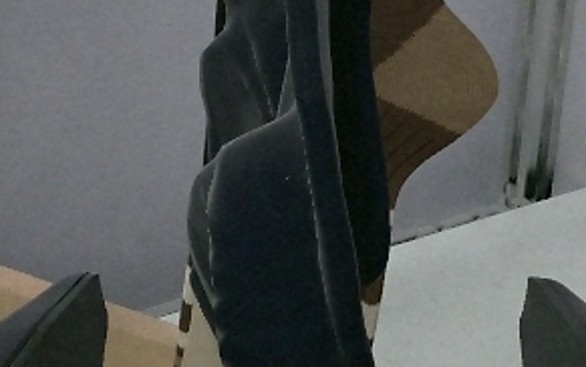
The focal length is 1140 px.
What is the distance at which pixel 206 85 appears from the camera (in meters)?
0.279

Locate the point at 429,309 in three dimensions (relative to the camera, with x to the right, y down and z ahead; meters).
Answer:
(0.078, 0.072, 0.644)

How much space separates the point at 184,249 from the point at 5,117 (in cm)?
15.2

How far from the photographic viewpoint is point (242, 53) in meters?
0.246

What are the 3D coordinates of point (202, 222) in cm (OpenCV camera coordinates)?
(-1.6, 0.7, 20.1)

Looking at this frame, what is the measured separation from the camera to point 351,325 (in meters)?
0.137

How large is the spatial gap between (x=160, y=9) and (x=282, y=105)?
449 millimetres

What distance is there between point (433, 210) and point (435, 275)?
15.0cm

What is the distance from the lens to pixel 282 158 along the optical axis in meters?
0.165

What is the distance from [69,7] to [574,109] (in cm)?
36.0

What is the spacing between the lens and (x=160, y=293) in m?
0.727

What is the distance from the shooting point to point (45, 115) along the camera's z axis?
63.4cm

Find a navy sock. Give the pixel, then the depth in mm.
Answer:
[248,218], 159 mm

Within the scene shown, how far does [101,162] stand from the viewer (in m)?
0.665

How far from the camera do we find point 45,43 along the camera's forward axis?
2.021 ft
